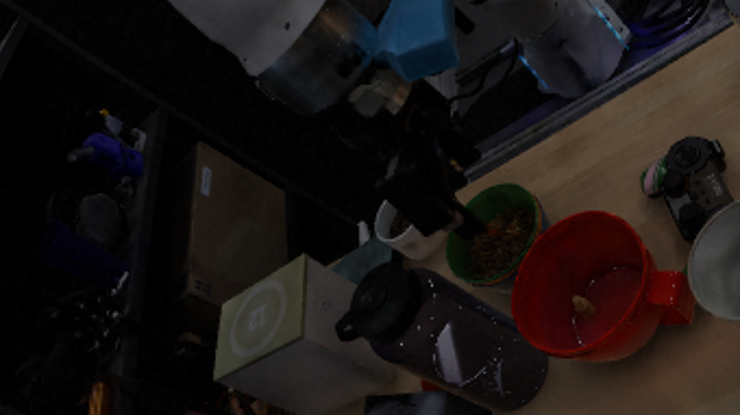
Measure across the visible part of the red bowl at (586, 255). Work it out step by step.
True size ≈ 12.6 cm
Edges: (548, 354), (646, 245)
Apparent size = √((646 - 548)² + (354 - 245)²) = 147 px
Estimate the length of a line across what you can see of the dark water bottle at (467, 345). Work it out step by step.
True size ≈ 8.7 cm
Edges: (444, 388), (489, 305)
Apparent size = √((489 - 444)² + (388 - 305)²) = 94 px
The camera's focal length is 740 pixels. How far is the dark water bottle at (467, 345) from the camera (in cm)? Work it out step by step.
Distance from the camera = focal length · true size / apparent size = 740 · 8.7 / 94 = 68.5 cm
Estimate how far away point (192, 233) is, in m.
1.44
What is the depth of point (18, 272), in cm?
150.9
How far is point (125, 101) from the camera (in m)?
1.62
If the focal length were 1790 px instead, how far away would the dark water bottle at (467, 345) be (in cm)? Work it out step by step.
Distance from the camera = focal length · true size / apparent size = 1790 · 8.7 / 94 = 165.7 cm
